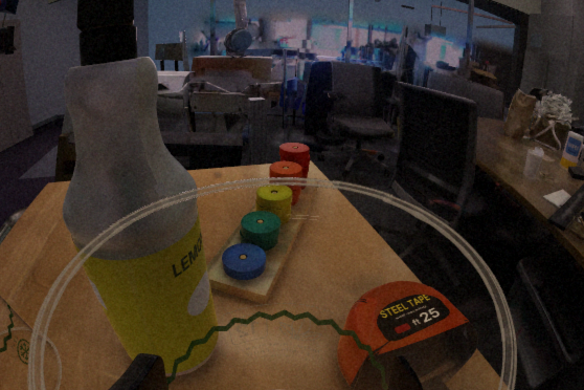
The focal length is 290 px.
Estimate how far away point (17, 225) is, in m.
0.27
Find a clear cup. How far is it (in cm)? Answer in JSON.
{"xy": [252, 319], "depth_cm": 9.9}
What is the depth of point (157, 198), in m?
0.11
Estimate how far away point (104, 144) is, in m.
0.10
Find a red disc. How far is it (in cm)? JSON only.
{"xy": [289, 153], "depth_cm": 34.7}
